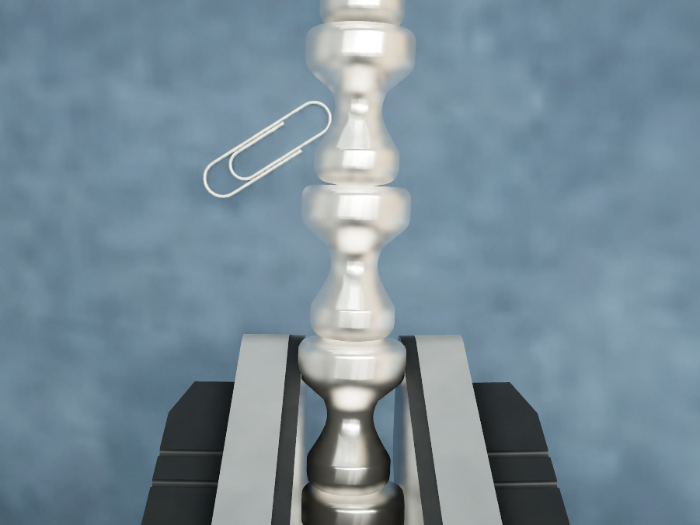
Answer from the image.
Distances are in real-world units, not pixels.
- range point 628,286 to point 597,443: 3 cm
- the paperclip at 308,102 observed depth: 18 cm
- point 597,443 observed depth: 19 cm
